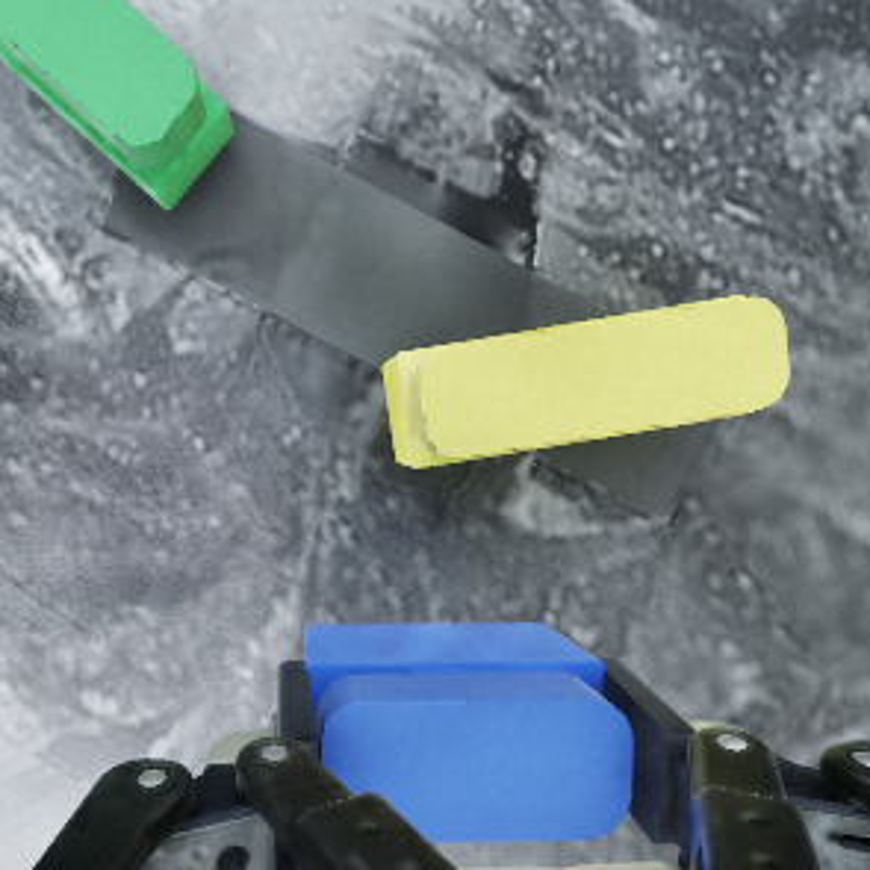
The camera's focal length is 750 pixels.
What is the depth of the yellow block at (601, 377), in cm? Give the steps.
Real size ≈ 9.8 cm
Opposite edges: (389, 413), (787, 347)
Size in the image = √((787 − 389)² + (413 − 347)²) = 403 px
Distance from the camera = focal length × real size / size in the image = 750 × 9.8 / 403 = 18.2 cm
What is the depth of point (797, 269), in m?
0.236
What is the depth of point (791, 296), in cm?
23.7
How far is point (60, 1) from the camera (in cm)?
18.7
